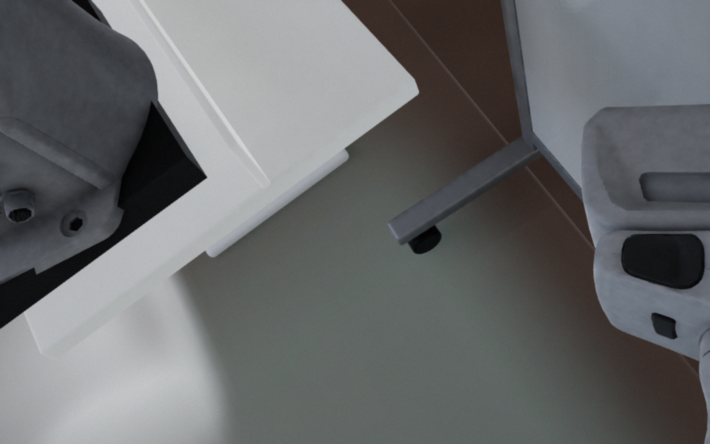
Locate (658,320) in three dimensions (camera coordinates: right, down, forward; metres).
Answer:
(0.127, 0.042, 0.315)

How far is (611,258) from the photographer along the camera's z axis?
12.22 inches

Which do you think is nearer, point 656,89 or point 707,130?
point 707,130

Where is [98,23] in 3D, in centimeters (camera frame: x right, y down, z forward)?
(-14.5, -11.2, 42.5)

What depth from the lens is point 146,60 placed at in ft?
1.472

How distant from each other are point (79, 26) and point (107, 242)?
0.119 meters

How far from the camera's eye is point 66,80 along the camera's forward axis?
37.8 cm

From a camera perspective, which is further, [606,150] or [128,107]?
[128,107]

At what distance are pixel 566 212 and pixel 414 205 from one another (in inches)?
10.12

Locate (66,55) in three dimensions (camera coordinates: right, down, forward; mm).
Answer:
(-146, -84, 380)

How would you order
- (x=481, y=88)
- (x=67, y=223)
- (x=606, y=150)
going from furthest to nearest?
(x=481, y=88) > (x=67, y=223) > (x=606, y=150)

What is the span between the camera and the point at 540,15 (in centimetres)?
82.3

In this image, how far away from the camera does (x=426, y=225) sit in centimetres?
119.5

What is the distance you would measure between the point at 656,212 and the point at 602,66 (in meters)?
0.475

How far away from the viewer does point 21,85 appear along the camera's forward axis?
35.4 centimetres

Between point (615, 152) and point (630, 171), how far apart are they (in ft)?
0.042

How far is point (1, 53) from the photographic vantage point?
1.134ft

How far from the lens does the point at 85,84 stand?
1.281 feet

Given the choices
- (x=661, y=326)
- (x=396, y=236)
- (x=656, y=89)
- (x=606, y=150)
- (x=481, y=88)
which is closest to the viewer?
(x=661, y=326)

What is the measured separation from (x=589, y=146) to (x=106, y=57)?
258 millimetres

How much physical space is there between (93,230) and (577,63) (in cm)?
58.2

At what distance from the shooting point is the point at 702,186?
32.8 cm

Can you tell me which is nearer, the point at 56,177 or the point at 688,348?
the point at 688,348
